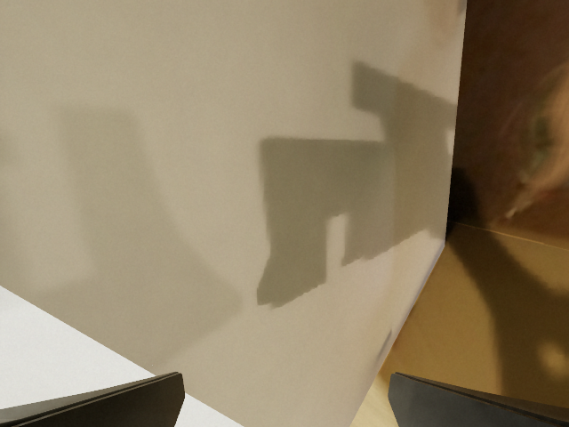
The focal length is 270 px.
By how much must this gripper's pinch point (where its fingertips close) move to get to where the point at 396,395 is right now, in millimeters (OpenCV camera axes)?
(37, 0, -7)

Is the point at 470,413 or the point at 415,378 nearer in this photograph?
the point at 470,413

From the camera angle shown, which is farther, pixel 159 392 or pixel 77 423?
pixel 159 392

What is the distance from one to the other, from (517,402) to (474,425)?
0.033ft

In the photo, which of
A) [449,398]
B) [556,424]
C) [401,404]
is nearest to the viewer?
[556,424]

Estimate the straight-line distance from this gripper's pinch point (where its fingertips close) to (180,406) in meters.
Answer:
0.037

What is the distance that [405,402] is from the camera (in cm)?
8.3

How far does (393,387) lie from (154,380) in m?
0.077

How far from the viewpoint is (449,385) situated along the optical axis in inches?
2.65

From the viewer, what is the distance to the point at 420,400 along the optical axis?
0.074 metres

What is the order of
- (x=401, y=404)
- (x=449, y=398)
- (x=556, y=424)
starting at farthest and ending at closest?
(x=401, y=404) > (x=449, y=398) > (x=556, y=424)

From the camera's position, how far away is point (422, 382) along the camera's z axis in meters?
0.075

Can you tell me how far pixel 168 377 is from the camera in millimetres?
83

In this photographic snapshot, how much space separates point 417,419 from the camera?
0.076 meters

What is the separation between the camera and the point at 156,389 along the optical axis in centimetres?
7.6

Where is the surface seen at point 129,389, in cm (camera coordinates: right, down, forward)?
(-3.7, 4.2, 6.5)

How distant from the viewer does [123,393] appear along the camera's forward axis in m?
0.061

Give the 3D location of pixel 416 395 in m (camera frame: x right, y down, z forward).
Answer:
(0.037, 0.051, 0.076)

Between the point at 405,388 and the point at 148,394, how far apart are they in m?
0.074

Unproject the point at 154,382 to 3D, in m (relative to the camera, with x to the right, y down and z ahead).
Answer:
(-0.036, 0.047, 0.075)

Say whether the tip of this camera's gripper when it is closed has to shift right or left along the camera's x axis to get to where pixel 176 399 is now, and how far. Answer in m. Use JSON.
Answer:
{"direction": "left", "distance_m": 0.036}

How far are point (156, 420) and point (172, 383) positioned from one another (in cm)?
1.1

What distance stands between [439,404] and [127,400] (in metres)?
0.075

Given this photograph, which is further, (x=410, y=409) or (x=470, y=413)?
(x=410, y=409)

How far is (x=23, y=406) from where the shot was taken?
1.86 inches

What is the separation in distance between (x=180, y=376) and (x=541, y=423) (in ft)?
0.308
